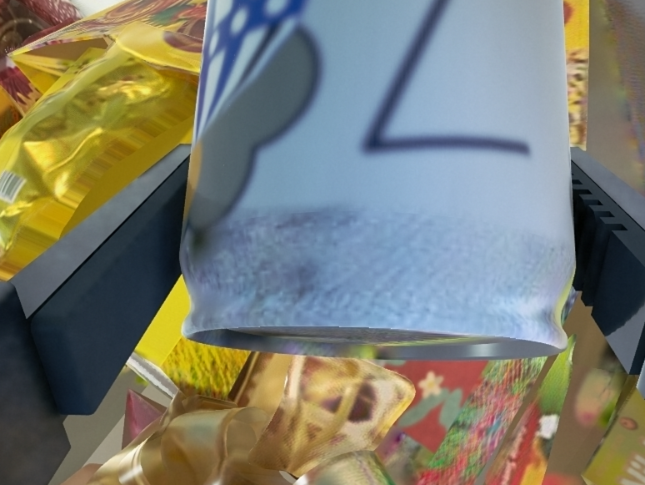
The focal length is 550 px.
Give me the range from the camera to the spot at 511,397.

Around 23.3 centimeters.

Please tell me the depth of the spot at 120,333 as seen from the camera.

That's 6.1 centimeters.

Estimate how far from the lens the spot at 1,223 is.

Close to 23.8 centimeters.

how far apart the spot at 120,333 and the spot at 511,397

They're about 21.0 centimeters apart.

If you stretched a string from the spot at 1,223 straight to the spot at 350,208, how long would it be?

They're about 22.6 centimeters apart.

